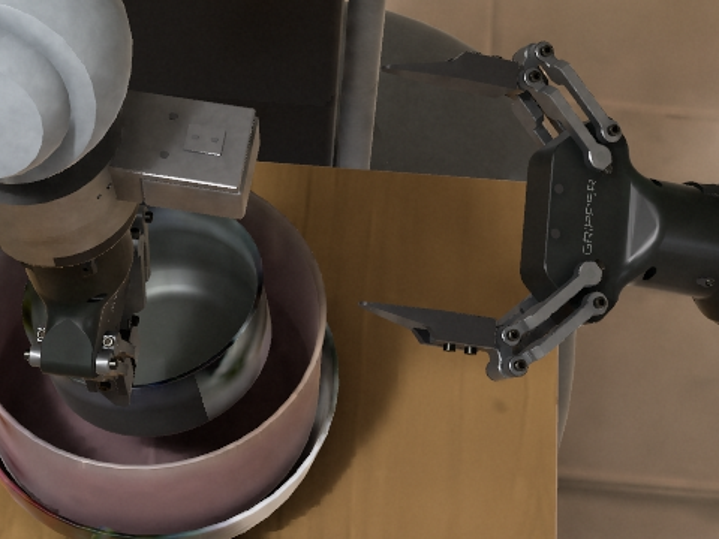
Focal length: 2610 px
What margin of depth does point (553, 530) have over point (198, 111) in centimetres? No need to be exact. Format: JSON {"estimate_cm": 30}
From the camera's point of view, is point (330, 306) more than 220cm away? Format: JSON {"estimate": false}
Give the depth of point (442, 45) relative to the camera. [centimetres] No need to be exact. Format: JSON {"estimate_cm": 219}
